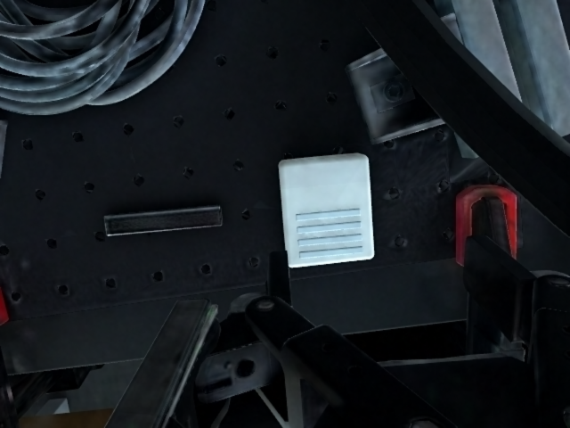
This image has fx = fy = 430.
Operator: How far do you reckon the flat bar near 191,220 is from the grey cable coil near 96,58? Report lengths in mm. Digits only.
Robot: 84
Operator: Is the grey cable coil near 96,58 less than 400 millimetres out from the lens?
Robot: Yes.
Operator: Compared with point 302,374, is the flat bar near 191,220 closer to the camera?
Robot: No.
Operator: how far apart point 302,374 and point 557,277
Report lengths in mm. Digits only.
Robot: 79
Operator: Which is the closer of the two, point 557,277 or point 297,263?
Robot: point 557,277
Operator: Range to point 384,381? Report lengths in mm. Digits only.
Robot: 81
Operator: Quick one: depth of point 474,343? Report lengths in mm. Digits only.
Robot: 225
